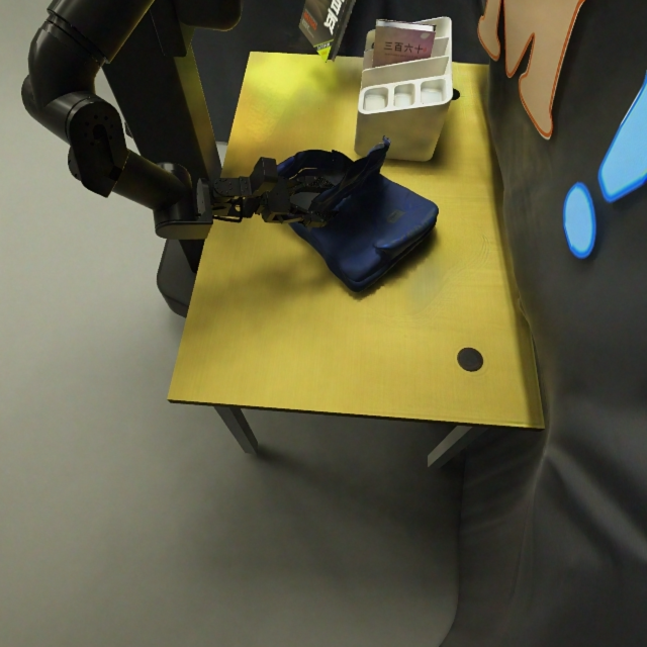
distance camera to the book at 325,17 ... 126.7 cm
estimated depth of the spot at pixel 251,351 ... 102.7 cm
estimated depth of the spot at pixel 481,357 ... 102.1 cm
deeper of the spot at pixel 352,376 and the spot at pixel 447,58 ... the spot at pixel 447,58
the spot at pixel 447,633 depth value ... 141.0 cm
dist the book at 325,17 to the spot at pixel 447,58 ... 35.2 cm
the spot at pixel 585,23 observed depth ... 67.0 cm
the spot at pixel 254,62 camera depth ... 149.1 cm
